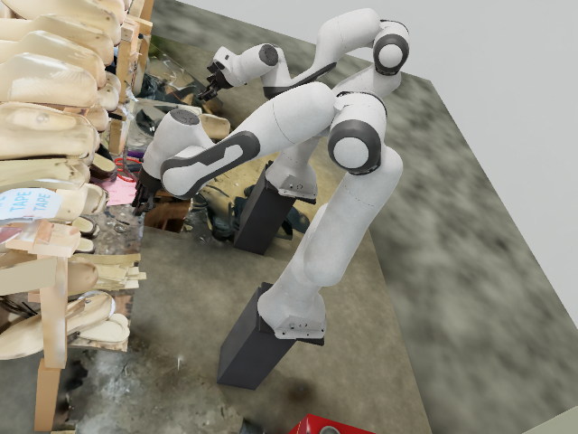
1. Which object, pixel (277, 166) or pixel (289, 267), has more distance to the camera?
pixel (277, 166)
2. Pixel (153, 142) to pixel (439, 394), how far? No need to be exact. Write numbers in words.
one hundred fifty-three centimetres
3. how far away is pixel (153, 142) from the camera in this shot
No need to be exact. Write numbers in words.
one hundred eight centimetres
